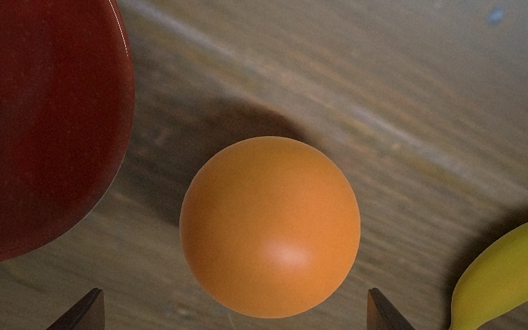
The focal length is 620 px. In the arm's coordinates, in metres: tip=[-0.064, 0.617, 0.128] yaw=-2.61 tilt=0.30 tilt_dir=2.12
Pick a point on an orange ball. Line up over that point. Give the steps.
Orange ball: pixel (285, 251)
Going straight down, the gripper lands at: (240, 197)
Gap right in the picture: about 0.016 m
Gap up in the picture: about -0.015 m
Picture right, in the arm's axes = (cos(yaw), sin(yaw)) = (cos(-2.61), sin(-2.61)) = (-0.862, -0.507)
Picture up, in the arm's axes = (-sin(yaw), cos(yaw)) = (0.507, -0.862)
Move = gap right * picture right + gap up * picture up = 0.016 * (-0.862, -0.507) + (-0.015) * (0.507, -0.862) = (-0.021, 0.005) m
New position = tip + move = (-0.064, 0.617) + (-0.021, 0.005) = (-0.085, 0.622) m
Length of the move = sqrt((-0.021)^2 + 0.005^2) = 0.022 m
Lined up before moving (within 0.02 m)? 0.022 >= 0.02, so no
